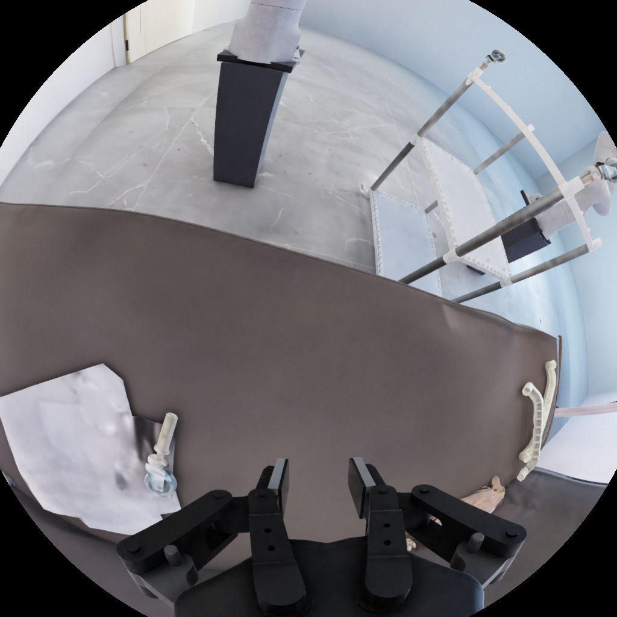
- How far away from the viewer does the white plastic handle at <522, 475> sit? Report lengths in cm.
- It's 36.3 cm away.
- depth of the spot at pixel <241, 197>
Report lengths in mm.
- I'd say 687 mm.
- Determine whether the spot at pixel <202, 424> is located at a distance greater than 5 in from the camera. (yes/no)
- Yes.
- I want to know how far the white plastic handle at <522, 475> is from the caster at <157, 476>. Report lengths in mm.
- About 845 mm, straight-line.
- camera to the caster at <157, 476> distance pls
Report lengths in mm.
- Estimated at 183 mm.
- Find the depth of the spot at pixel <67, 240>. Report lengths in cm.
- 20.9 cm.
